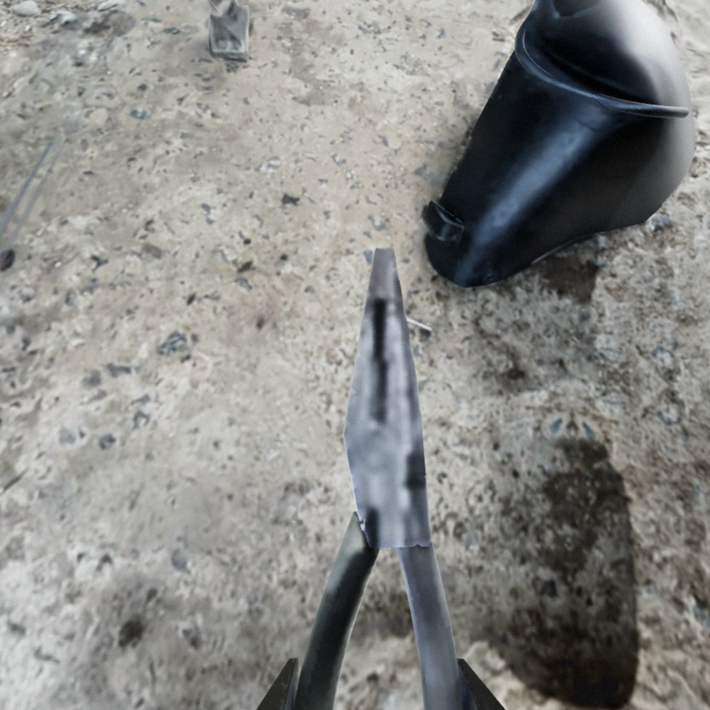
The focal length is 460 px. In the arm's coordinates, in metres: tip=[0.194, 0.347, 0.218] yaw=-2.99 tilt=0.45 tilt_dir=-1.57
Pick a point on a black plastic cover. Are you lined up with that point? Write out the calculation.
Black plastic cover: at (554, 108)
Spot straight below the gripper: (342, 592)
Gap right in the image ~ 0.123 m
Gap up in the image ~ 0.281 m
Image right, in the arm's axes = (cos(yaw), sin(yaw)) = (cos(-2.99), sin(-2.99)) = (-0.989, -0.151)
Image up, in the arm's axes = (-sin(yaw), cos(yaw)) = (0.151, -0.989)
Move = gap right * image right + gap up * image up = 0.123 * (-0.989, -0.151) + 0.281 * (0.151, -0.989) = (-0.079, -0.296) m
Goal = tip + move = (0.194, 0.347) + (-0.079, -0.296) = (0.115, 0.051) m
Distance to move = sqrt((-0.079)**2 + (-0.296)**2) = 0.306 m
Lined up (within 0.02 m)? 0.306 >= 0.02, so no
